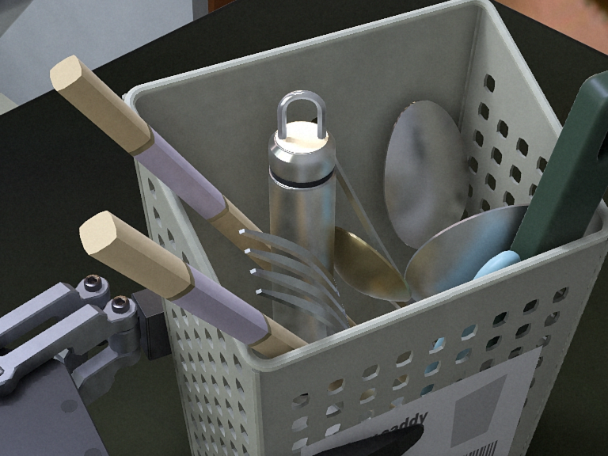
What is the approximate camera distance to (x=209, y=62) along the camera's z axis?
58.9 cm

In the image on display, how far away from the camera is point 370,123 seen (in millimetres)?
327

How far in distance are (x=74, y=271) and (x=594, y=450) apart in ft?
0.752

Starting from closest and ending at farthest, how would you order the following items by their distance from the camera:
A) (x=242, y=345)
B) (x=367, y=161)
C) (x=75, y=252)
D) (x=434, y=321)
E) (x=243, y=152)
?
(x=242, y=345) < (x=434, y=321) < (x=243, y=152) < (x=367, y=161) < (x=75, y=252)

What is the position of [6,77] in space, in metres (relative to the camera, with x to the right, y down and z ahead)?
(-0.492, -0.248, 1.768)

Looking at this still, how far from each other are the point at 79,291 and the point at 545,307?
14.3 centimetres

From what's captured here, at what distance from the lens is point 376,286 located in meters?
0.296

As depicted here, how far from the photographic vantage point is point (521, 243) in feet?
0.969

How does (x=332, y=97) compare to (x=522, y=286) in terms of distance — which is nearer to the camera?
(x=522, y=286)

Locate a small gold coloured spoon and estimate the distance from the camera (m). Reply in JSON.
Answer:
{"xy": [369, 275], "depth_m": 0.293}

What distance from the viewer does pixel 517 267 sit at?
0.282 m

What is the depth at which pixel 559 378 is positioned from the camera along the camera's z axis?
430 millimetres

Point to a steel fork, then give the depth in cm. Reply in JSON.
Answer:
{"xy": [328, 296], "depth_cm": 27.7}

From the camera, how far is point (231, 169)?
12.24 inches

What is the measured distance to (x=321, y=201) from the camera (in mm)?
276

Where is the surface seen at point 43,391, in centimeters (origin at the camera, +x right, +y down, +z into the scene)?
(-7.5, 4.7, 30.6)

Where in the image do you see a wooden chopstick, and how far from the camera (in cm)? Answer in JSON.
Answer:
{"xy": [142, 147], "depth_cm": 24.5}

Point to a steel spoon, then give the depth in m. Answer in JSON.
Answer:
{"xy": [435, 172], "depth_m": 0.332}

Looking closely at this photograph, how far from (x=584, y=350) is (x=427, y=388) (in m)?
0.152

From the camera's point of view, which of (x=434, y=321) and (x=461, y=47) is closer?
(x=434, y=321)

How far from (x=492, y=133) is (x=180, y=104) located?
103 mm
